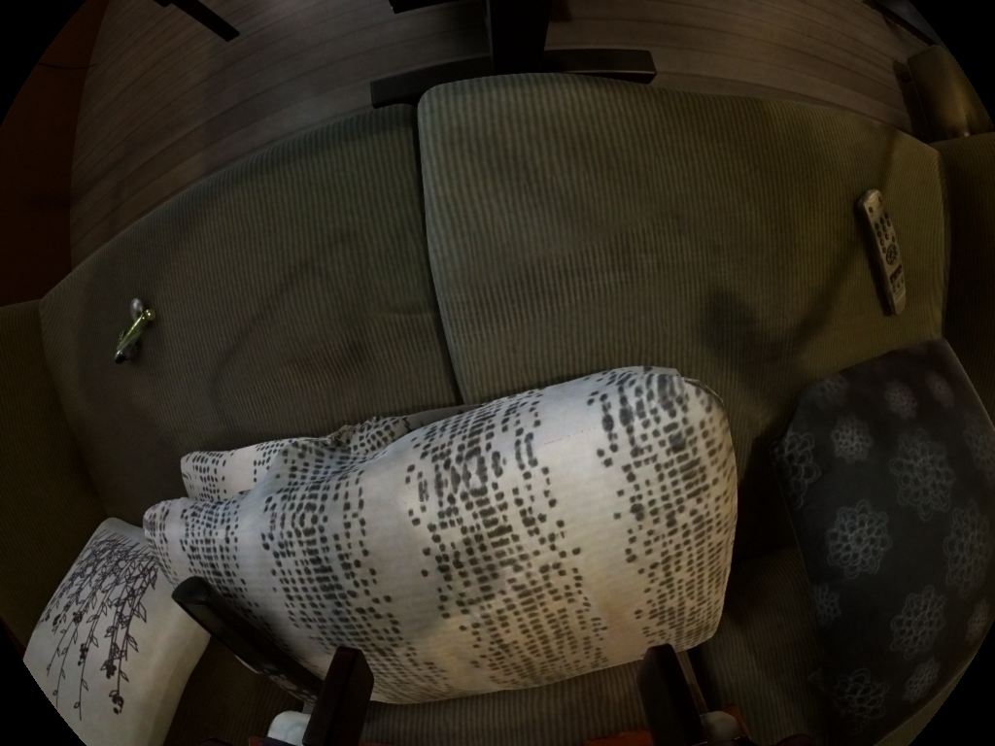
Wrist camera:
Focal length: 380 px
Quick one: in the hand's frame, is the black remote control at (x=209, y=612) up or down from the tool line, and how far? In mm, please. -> The TCP, moving up or down in the tool frame to center on the black remote control at (x=209, y=612), needs to go 109 millimetres down.
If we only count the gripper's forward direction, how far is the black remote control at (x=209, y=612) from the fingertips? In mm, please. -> The black remote control at (x=209, y=612) is 56 millimetres ahead.
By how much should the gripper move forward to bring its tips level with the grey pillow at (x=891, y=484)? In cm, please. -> The grey pillow at (x=891, y=484): 11.2 centimetres.
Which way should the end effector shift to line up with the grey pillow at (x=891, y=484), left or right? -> The answer is right.
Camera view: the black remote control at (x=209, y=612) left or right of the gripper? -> For the black remote control at (x=209, y=612), it's left.
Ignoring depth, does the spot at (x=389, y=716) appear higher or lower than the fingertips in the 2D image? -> In the 2D image, the spot at (x=389, y=716) appears lower than the fingertips.
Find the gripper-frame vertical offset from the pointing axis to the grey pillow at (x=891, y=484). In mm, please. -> The TCP, moving up or down in the gripper frame to center on the grey pillow at (x=891, y=484), needs to go 58 millimetres down.
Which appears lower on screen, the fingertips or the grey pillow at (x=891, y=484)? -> The fingertips are lower in the 2D image.
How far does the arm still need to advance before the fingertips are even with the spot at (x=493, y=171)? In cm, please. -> Looks like 23.5 centimetres.
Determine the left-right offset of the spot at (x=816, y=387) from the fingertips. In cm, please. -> Just about 36.3 centimetres to the right.
